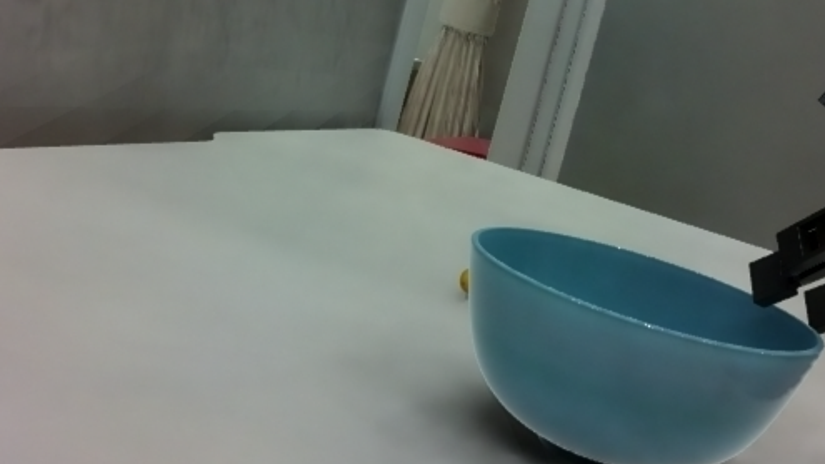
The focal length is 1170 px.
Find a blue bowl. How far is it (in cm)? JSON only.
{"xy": [655, 346], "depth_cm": 41.2}
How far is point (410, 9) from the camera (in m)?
1.372
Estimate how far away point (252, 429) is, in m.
0.421
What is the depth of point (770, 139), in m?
1.961
